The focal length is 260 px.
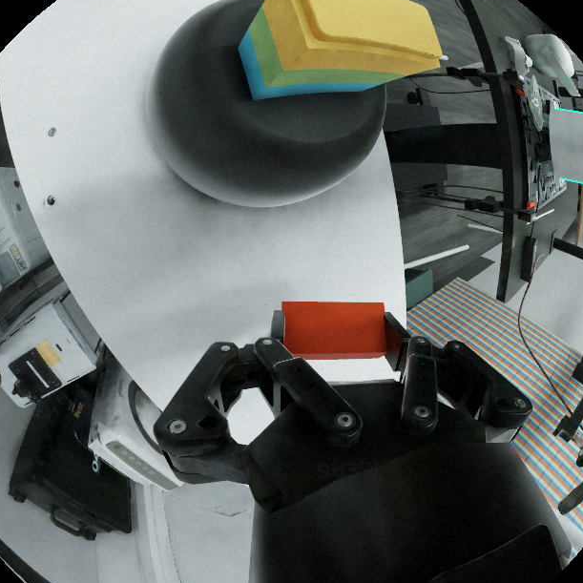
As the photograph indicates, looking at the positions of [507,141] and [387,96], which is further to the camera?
[387,96]

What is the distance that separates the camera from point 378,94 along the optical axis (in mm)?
122

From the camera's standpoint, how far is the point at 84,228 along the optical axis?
0.464 ft

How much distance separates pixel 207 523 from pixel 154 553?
276mm

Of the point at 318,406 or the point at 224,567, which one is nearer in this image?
the point at 318,406

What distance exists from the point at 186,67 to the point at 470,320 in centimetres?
140.2

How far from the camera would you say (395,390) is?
0.089 m

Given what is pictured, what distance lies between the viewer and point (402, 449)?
0.203 feet

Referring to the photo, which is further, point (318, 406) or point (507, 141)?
point (507, 141)

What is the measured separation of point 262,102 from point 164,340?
0.184 m

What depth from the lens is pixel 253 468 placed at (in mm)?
59

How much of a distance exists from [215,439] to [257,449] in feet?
0.041

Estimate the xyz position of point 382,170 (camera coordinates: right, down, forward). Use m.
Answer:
(0.085, -0.114, 0.220)

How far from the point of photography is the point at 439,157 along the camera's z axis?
0.480 metres

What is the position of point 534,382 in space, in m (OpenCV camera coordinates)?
(1.007, 0.353, 0.709)

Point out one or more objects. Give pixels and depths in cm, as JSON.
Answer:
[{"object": "yellow toy brick", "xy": [314, 32], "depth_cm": 5.0}, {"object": "green toy brick", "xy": [260, 42], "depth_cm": 6.9}, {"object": "black bowl", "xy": [260, 162], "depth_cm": 12.2}, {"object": "red toy brick", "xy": [309, 338], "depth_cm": 14.8}]

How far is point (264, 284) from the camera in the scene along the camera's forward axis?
8.49 inches

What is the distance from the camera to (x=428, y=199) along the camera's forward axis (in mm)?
1362
